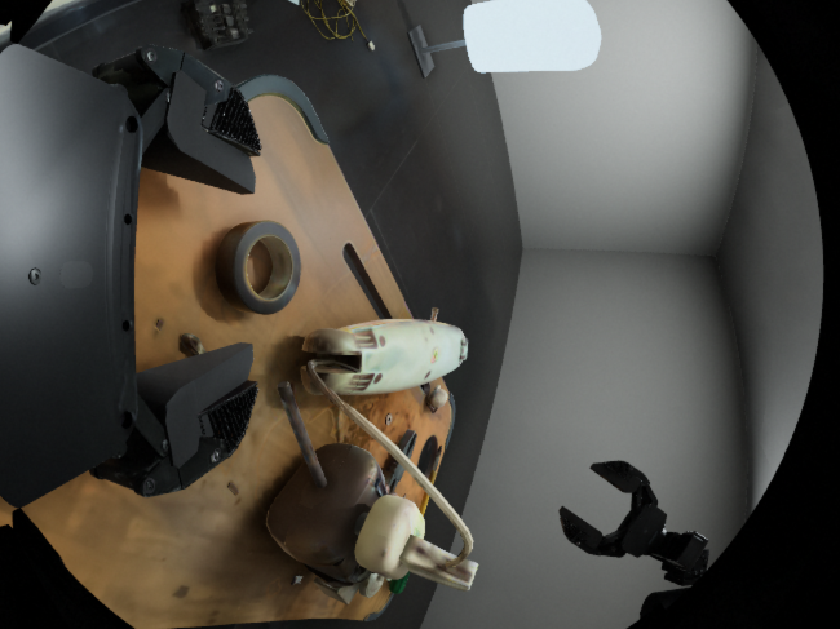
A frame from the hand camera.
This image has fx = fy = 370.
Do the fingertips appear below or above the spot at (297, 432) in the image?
In the image, the fingertips are above the spot at (297, 432).
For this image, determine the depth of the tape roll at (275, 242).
Depth: 22.0cm.
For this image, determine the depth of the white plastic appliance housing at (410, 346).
Depth: 32.6cm.
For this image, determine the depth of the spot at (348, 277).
Depth: 31.4cm.
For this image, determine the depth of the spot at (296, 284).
Depth: 23.0cm.
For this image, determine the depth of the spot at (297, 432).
Depth: 20.5cm.
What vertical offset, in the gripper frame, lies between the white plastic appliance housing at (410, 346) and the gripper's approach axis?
You need 7.0cm down.
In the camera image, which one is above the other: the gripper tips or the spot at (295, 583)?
In the camera image, the gripper tips are above the spot at (295, 583).
